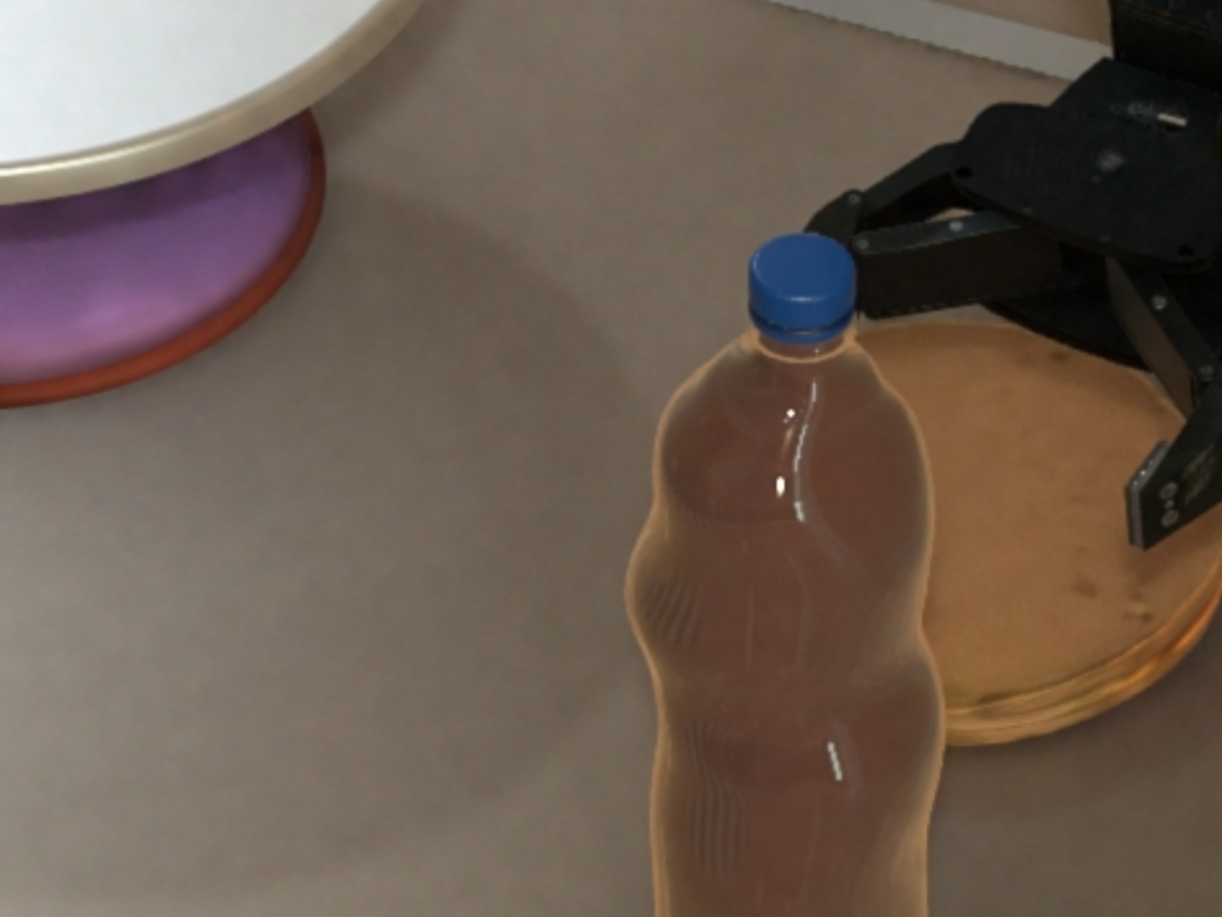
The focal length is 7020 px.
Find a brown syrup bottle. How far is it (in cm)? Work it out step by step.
Position in the image: (780, 630)
Edges: (631, 624), (921, 609)
Span in the image = √((921 - 631)² + (624 - 609)²) = 290 px
Physical span ≈ 7.7 cm
Distance from the camera = focal length · physical span / span in the image = 7020 · 7.7 / 290 = 186.4 cm
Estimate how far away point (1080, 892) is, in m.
2.02
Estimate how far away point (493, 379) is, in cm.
220.0
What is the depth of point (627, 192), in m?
2.27
